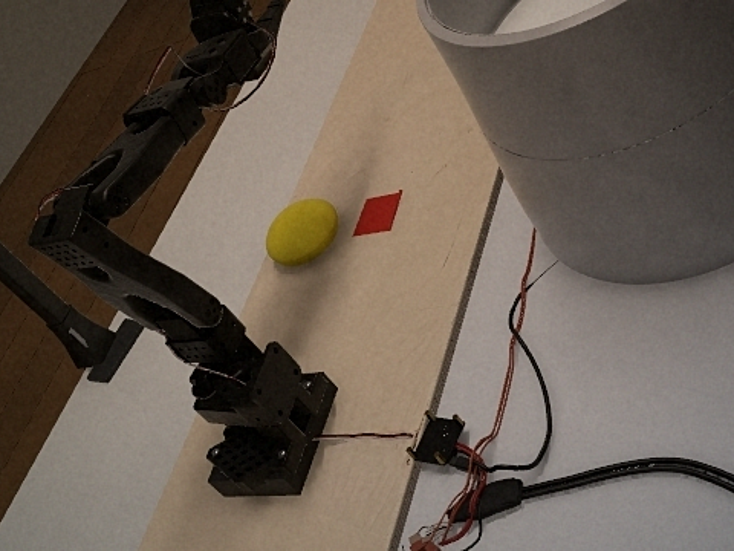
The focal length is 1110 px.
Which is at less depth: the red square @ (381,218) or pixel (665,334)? pixel (665,334)
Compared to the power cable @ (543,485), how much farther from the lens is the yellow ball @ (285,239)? 292 mm
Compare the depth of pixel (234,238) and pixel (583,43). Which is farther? pixel (234,238)
